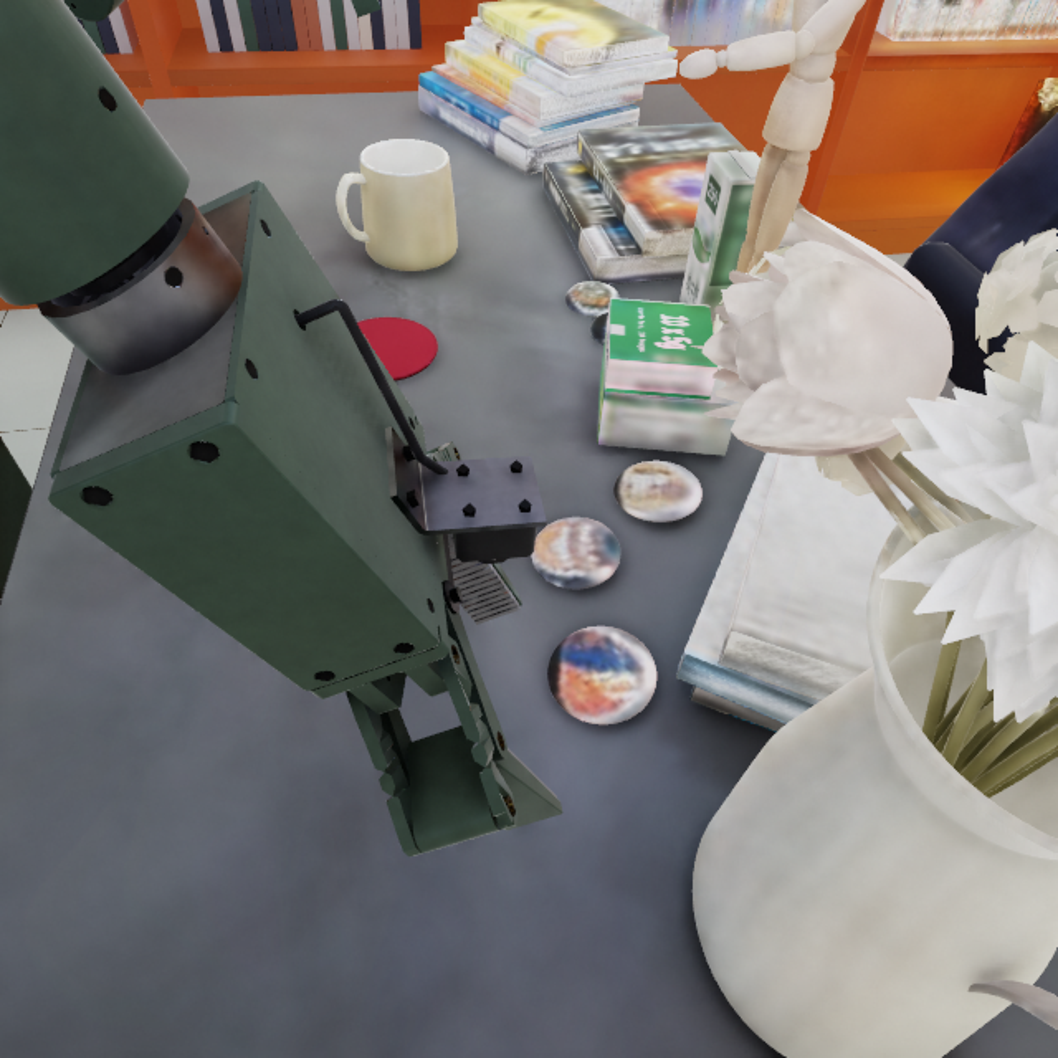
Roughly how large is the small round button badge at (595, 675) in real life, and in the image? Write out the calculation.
True span: about 6.0 cm
Edge pixels: (547, 675), (656, 675)
Span in the image = 656 - 547 = 109 px
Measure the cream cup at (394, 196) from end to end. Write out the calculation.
True span: about 11.8 cm
Edge pixels: (389, 140), (402, 270)
Span in the image = sqrt((402 - 389)^2 + (270 - 140)^2) = 131 px
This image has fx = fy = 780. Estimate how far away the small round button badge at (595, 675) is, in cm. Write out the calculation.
Distance = focal length * true span / span in the image = 780 * 6.0 / 109 = 42.9 cm
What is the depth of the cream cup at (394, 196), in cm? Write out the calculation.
Distance = focal length * true span / span in the image = 780 * 11.8 / 131 = 70.3 cm
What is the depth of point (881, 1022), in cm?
26.8
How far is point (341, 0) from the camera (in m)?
1.701
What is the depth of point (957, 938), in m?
0.234
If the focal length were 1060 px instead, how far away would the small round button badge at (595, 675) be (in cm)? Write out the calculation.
Distance = focal length * true span / span in the image = 1060 * 6.0 / 109 = 58.3 cm
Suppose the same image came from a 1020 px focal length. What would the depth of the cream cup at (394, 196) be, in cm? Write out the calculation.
Distance = focal length * true span / span in the image = 1020 * 11.8 / 131 = 91.9 cm
